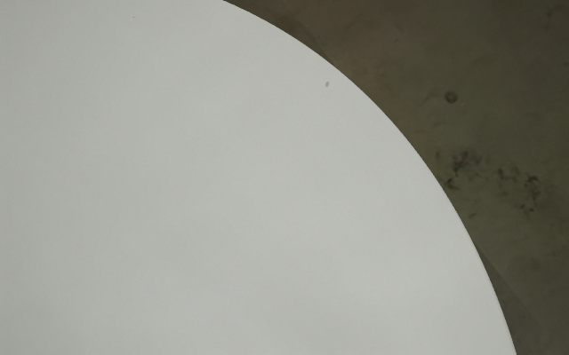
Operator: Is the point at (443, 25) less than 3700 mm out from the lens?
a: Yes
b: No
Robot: a
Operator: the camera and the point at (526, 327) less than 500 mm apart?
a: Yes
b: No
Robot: b
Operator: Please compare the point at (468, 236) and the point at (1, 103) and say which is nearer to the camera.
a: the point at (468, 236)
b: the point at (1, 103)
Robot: a
